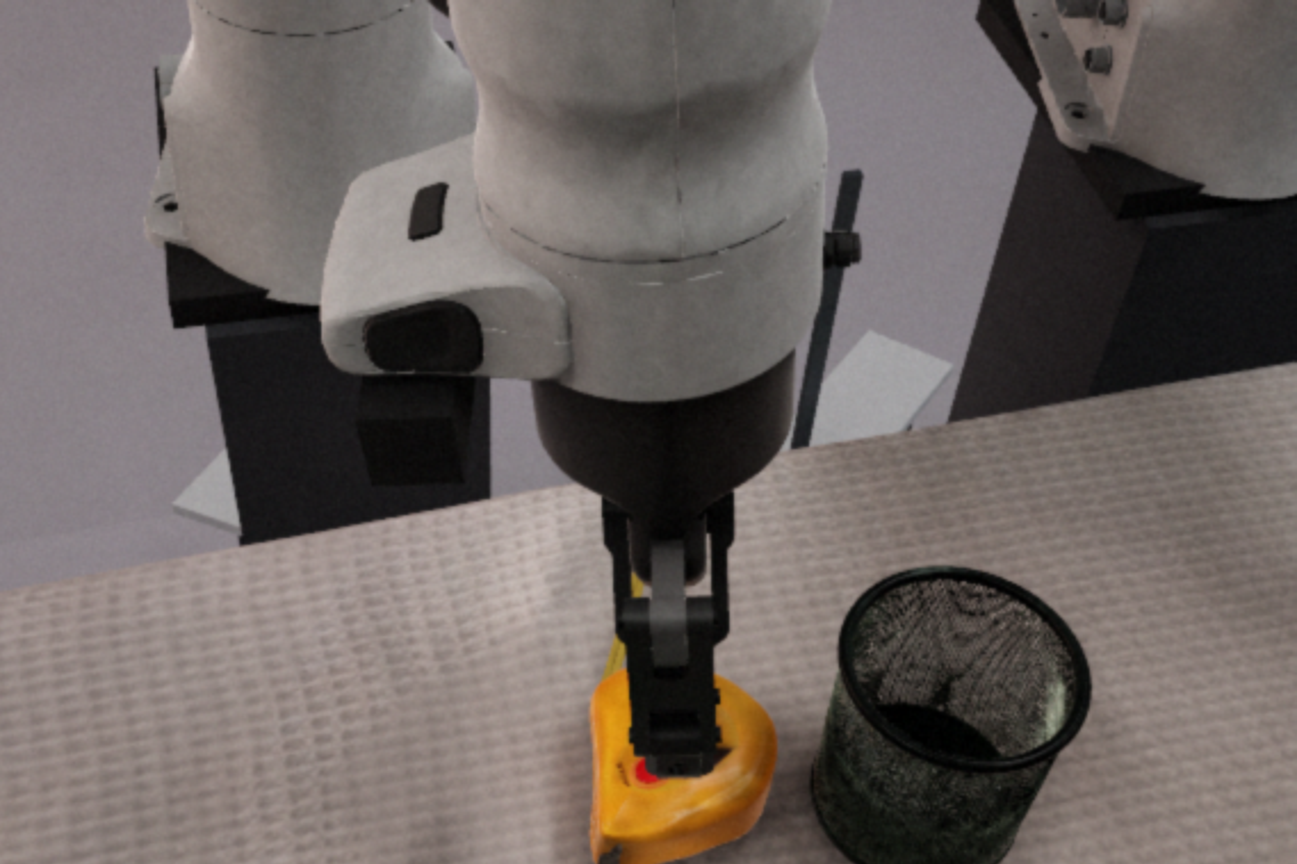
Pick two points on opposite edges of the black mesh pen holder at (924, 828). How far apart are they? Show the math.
True size ≈ 7.8 cm
Edge pixels: (836, 676), (1043, 779)
Apparent size = √((1043 − 836)² + (779 − 676)²) = 231 px
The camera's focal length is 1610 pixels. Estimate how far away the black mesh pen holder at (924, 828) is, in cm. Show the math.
Depth = focal length × true size ÷ apparent size = 1610 × 7.8 ÷ 231 = 54.4 cm
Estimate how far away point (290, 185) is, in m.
0.746
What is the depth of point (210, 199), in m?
0.771
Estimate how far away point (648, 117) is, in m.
0.344
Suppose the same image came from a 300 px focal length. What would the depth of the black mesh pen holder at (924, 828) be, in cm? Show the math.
Depth = focal length × true size ÷ apparent size = 300 × 7.8 ÷ 231 = 10.1 cm
